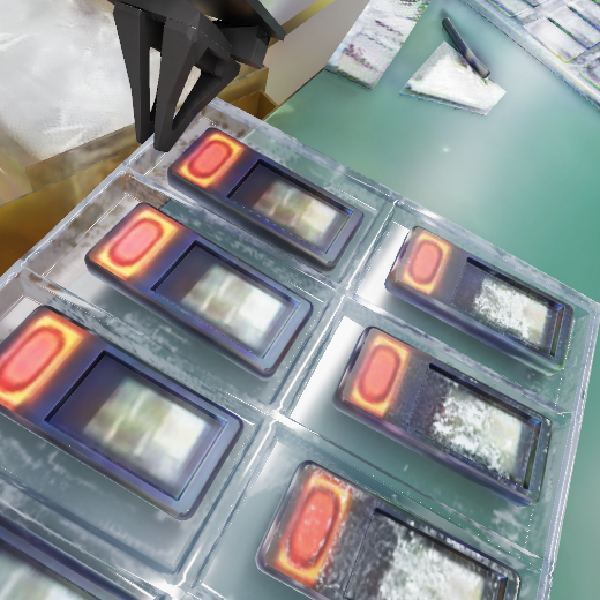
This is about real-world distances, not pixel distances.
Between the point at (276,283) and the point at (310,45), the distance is 165.3 centimeters.
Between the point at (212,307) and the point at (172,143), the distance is 12.9 centimeters.
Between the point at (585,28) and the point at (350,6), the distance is 154.9 centimeters.
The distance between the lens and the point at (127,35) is 28.7 centimeters.
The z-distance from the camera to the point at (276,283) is 28.8 centimeters.
